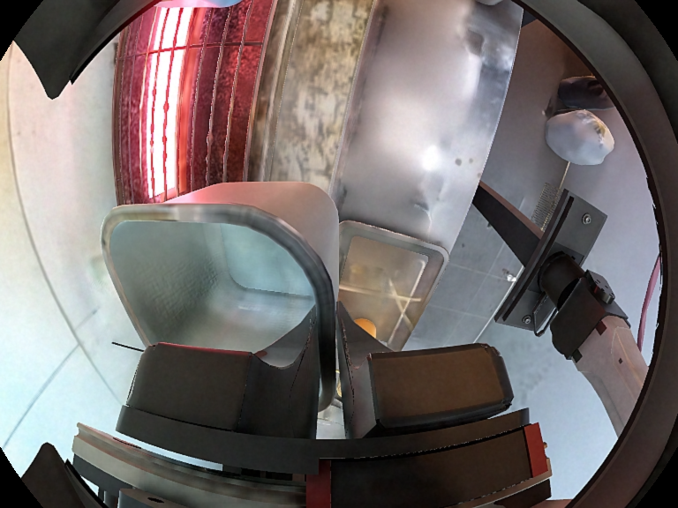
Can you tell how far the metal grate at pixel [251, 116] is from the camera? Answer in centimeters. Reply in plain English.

The metal grate at pixel [251, 116] lies at roughly 20.9 centimeters from the camera.

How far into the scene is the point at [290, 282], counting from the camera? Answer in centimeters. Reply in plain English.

Measured from the camera, the point at [290, 282] is 21.8 centimeters away.

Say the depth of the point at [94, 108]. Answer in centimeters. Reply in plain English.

The distance from the camera to the point at [94, 108] is 22.9 centimeters.

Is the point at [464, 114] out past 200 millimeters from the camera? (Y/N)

Y

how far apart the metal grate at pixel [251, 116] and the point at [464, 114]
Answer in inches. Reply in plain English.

Measured point to point, the metal grate at pixel [251, 116] and the point at [464, 114] are 13.5 inches apart.

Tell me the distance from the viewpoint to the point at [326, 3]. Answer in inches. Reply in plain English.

The range from the camera to the point at [326, 3] is 6.9 inches.

